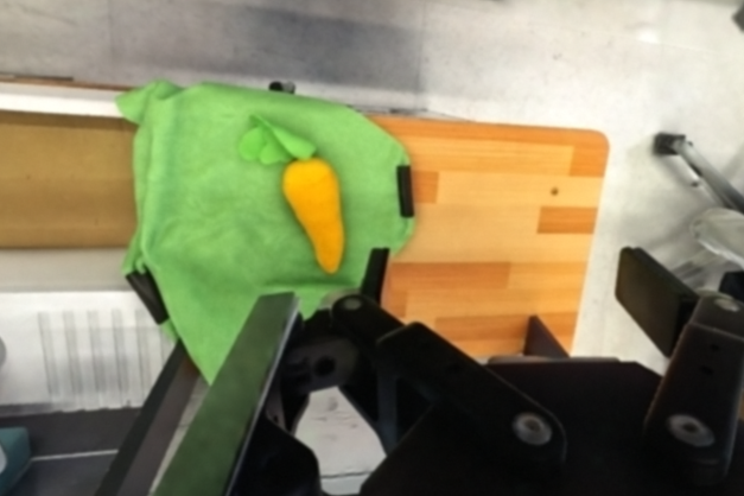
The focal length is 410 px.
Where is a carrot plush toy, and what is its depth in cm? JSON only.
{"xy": [304, 176], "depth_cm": 31.6}
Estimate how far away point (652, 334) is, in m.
0.13
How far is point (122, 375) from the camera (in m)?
0.37
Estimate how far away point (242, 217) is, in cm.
34.5
